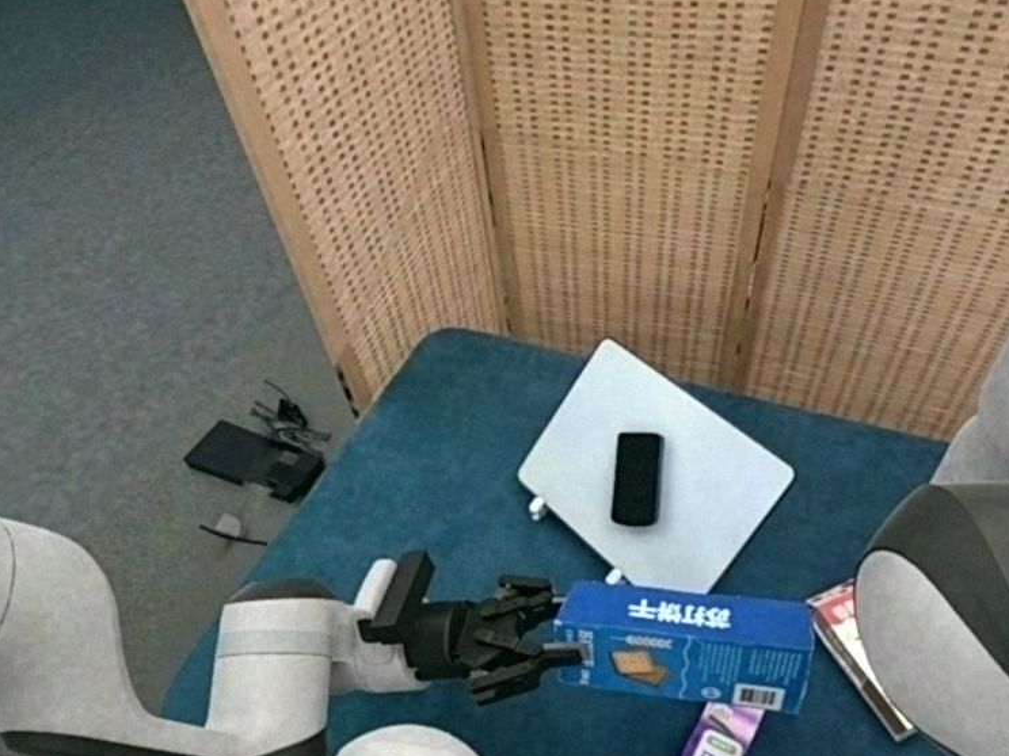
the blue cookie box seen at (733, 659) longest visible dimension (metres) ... 0.211
